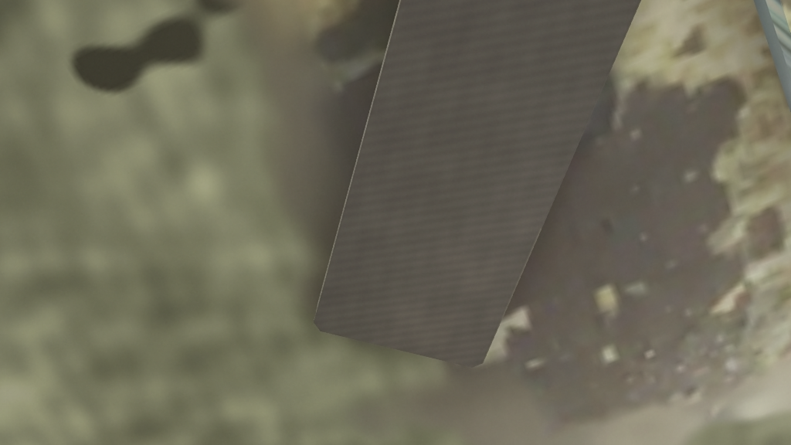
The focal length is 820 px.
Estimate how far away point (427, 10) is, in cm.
7.3
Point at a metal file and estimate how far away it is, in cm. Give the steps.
Position in the image: (461, 87)
Opposite edges: (363, 134), (560, 187)
Apparent size = sqrt((560 - 363)**2 + (187 - 134)**2) = 204 px
Real size ~ 2.0 cm
Distance = focal length * real size / apparent size = 820 * 2.0 / 204 = 8.0 cm
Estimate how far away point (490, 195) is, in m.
0.083
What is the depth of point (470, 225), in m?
0.085
